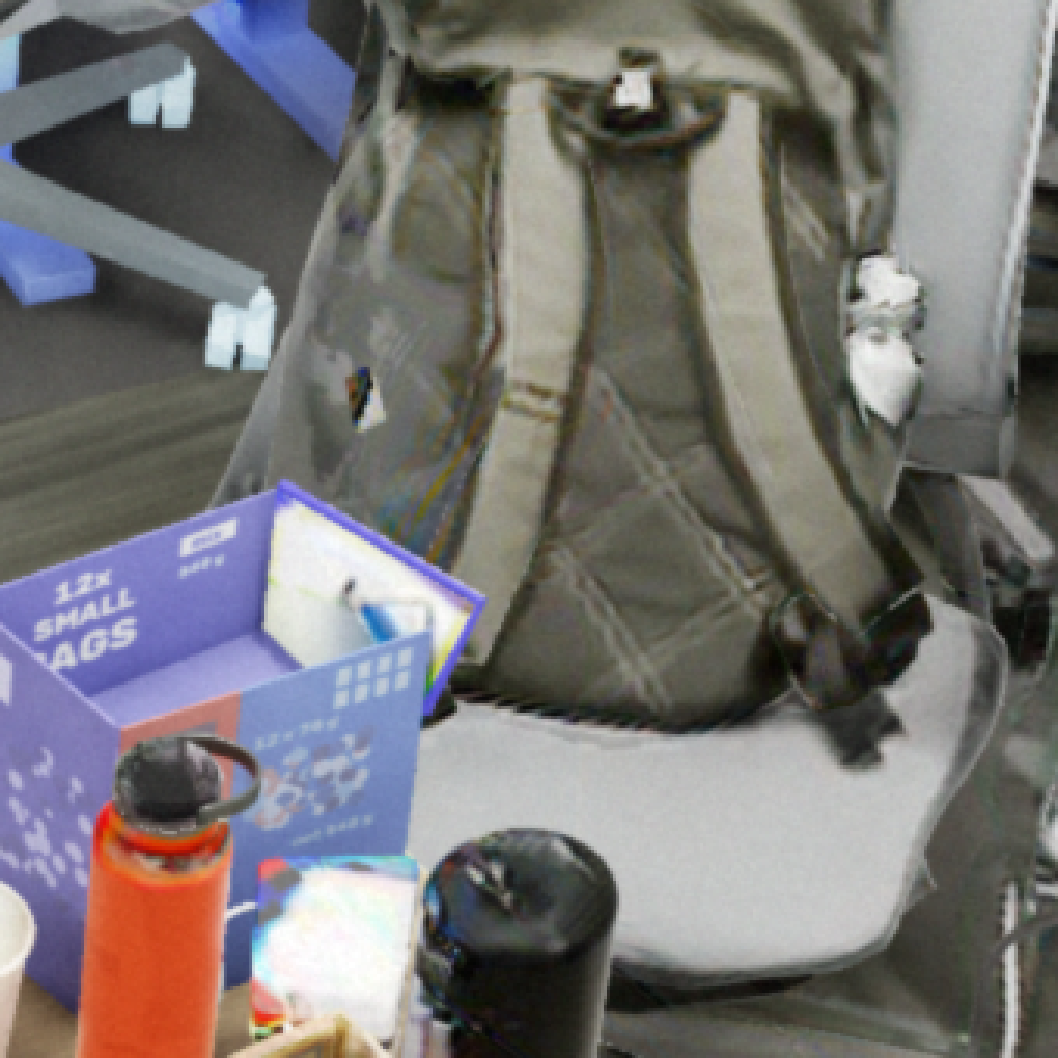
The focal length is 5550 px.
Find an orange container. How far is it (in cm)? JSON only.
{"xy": [150, 991], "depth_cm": 293.8}
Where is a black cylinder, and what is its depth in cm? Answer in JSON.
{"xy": [480, 981], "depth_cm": 293.8}
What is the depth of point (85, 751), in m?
2.992
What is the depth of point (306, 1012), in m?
2.945
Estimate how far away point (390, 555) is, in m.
3.096
